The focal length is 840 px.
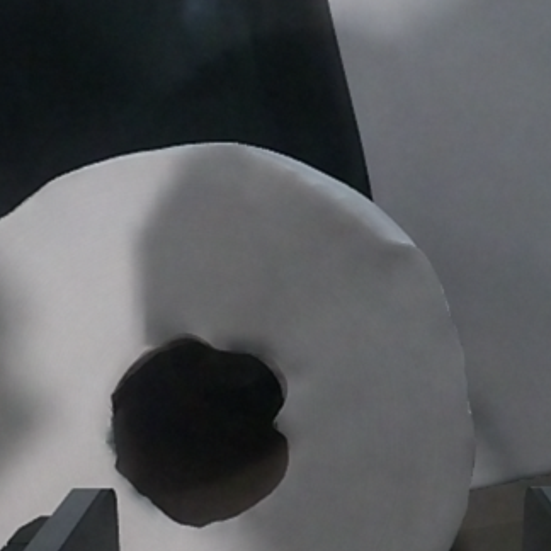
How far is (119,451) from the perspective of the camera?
20.6cm

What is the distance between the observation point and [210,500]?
0.711 feet

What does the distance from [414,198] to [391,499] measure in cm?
12.3

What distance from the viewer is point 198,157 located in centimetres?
18.6

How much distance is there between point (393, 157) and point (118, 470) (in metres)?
0.145

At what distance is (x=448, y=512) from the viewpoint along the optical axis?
0.632 feet

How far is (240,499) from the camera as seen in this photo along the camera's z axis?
21.3 cm

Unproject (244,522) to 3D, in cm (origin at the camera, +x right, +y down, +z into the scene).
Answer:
(-0.7, 5.9, 19.7)

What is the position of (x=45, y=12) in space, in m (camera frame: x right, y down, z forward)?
(-0.076, -0.087, 0.284)

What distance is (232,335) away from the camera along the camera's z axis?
0.626ft

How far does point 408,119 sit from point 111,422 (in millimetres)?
149

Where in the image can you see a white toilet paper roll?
(28, 346)

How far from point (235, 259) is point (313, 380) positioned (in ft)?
0.108

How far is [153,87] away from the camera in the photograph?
0.285 meters

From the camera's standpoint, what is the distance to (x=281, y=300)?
189mm
